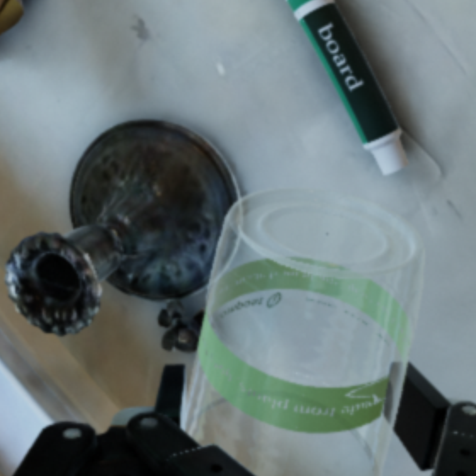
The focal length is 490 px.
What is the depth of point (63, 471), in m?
0.095
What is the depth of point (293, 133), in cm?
20.2
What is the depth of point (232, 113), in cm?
20.8
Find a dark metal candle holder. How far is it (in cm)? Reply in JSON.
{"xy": [136, 175], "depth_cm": 22.3}
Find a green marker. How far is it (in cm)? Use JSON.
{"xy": [339, 62], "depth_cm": 16.7}
